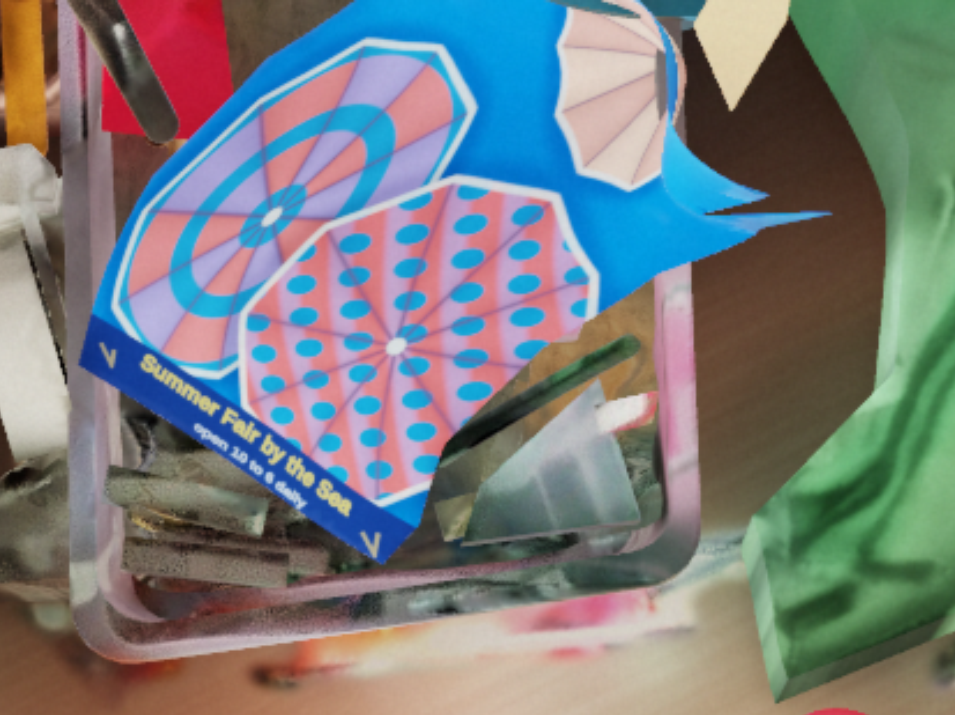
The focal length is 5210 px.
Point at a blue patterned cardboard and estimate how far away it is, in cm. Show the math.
Location: (405, 248)
Opposite edges: (271, 55), (517, 370)
Size in pixels = √((517 - 271)² + (370 - 55)²) = 400 px
Real size ≈ 16.2 cm
Depth = focal length · real size / size in pixels = 5210 · 16.2 / 400 = 211.0 cm
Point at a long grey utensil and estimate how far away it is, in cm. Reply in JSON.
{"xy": [119, 35], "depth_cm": 196.5}
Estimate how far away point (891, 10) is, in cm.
200.5
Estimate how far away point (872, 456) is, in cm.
200.1
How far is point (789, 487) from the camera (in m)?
2.005
